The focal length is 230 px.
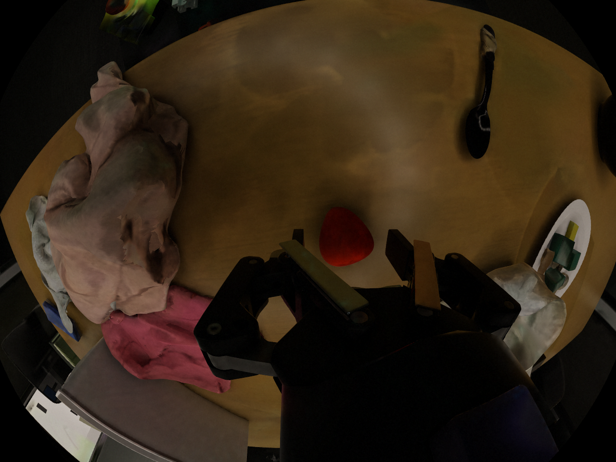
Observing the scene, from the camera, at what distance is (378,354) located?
0.06 metres

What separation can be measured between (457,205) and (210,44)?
0.27 m

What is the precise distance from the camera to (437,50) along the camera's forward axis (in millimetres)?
135

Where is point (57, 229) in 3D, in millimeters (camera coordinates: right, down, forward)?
(-170, -1, 88)

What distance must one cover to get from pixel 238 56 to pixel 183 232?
16.6 cm

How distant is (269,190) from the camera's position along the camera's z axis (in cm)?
18.7

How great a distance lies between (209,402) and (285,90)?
20.25 inches

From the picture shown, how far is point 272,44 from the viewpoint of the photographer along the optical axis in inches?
5.46

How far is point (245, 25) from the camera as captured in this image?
130mm

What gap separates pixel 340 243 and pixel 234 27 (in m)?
0.20

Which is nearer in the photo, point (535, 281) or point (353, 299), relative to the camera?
point (353, 299)

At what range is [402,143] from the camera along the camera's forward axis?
17.1 centimetres

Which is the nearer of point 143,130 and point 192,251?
point 143,130

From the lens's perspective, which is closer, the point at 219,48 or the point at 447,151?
the point at 219,48

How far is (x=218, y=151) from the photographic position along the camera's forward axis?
173 mm

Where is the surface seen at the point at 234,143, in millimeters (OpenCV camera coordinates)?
(-59, -71, 171)

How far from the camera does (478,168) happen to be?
0.18 meters

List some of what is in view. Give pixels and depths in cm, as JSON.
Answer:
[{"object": "dark green block", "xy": [557, 243], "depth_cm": 19.2}, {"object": "pale pink cloth", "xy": [98, 243], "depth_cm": 10.2}, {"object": "red fruit", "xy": [351, 245], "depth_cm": 16.0}, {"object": "black spoon", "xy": [479, 114], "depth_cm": 15.3}]
